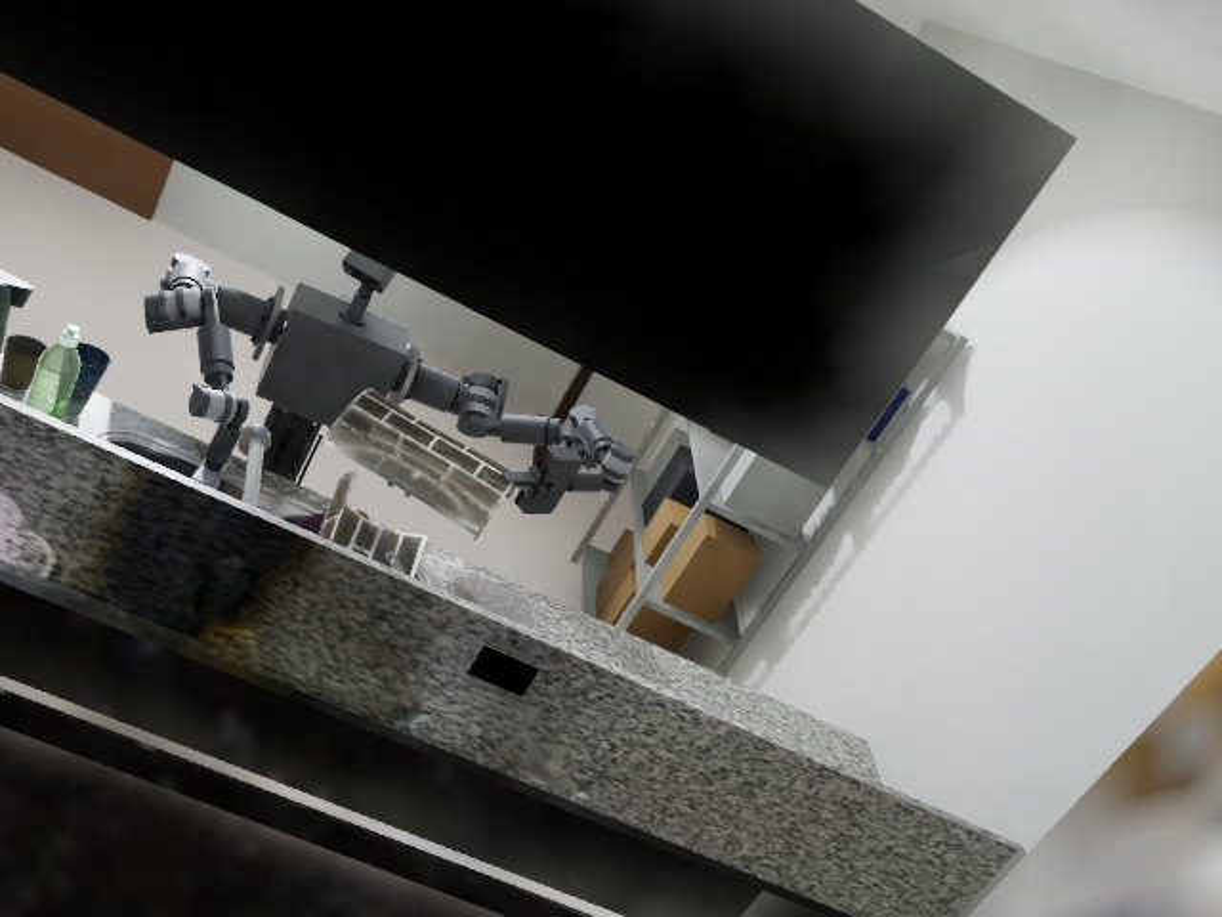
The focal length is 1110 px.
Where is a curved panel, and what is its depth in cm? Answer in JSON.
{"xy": [424, 476], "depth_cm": 228.4}
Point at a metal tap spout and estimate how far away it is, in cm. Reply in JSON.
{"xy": [258, 438], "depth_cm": 205.5}
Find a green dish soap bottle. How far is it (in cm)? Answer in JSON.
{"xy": [63, 371], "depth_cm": 209.6}
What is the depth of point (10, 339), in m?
2.323
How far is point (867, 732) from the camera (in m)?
2.941
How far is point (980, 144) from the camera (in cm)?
161.0
